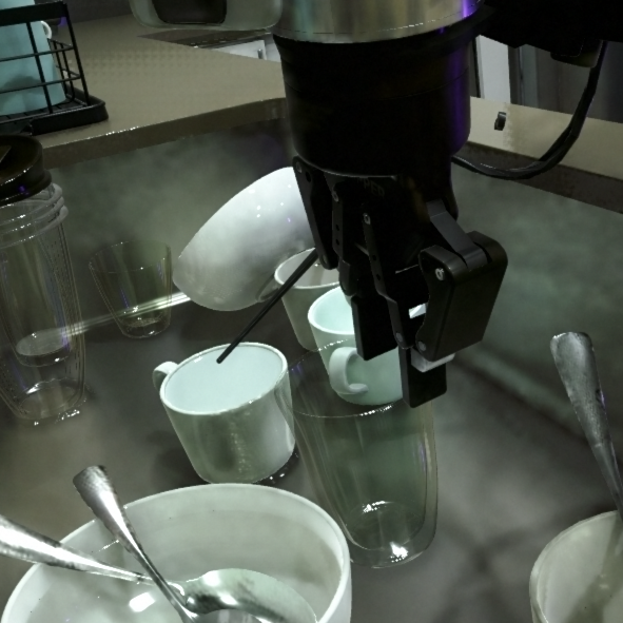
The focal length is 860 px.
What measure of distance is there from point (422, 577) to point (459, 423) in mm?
149

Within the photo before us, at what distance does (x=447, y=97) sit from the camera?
317 mm

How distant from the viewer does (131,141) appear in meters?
0.812

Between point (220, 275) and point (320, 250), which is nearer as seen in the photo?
point (320, 250)

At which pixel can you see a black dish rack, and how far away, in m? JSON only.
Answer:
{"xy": [96, 111], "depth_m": 0.851}

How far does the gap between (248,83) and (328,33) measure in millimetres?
693

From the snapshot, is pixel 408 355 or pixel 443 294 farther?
pixel 408 355

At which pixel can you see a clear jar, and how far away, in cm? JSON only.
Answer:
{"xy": [5, 285], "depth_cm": 63.4}

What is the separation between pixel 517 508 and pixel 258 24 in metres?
0.341

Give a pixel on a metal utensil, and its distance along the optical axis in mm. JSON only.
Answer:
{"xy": [566, 355], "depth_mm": 420}

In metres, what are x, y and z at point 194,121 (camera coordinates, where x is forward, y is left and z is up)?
(0.832, 0.113, 0.183)

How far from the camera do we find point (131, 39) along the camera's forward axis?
5.322ft

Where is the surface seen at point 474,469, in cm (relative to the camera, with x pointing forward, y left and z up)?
(56.1, -10.8, -10.4)

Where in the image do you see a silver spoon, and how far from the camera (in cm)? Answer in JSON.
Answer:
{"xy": [16, 542], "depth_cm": 43.9}

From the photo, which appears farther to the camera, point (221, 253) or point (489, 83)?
point (489, 83)

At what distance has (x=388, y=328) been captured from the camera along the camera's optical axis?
17.10 inches

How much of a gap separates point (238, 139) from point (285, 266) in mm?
179

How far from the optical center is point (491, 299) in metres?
0.341

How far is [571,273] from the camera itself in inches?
21.66

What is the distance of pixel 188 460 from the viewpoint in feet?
2.090

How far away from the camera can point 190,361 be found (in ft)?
2.046
